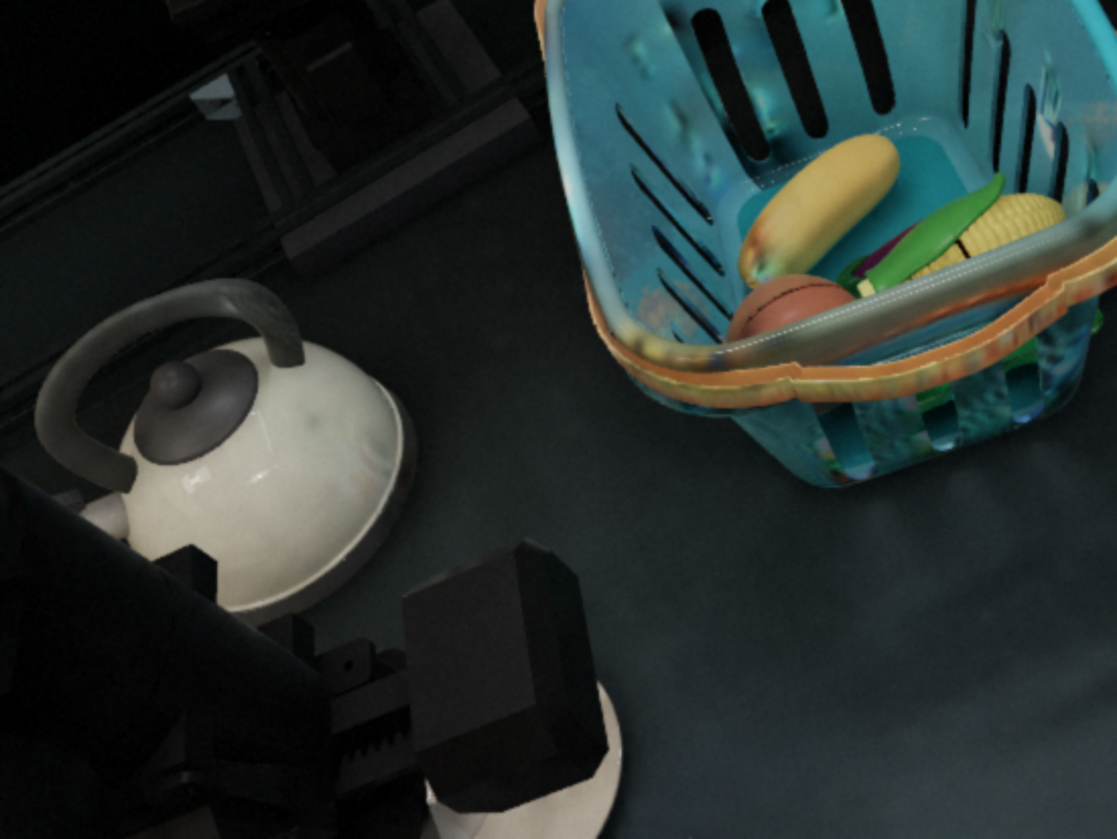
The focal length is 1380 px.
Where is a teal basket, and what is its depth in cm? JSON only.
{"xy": [587, 33], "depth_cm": 55.8}
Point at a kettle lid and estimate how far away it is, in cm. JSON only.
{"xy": [193, 415], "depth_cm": 54.5}
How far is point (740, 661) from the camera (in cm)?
48.7
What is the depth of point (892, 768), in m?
0.445
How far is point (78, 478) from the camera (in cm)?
66.3
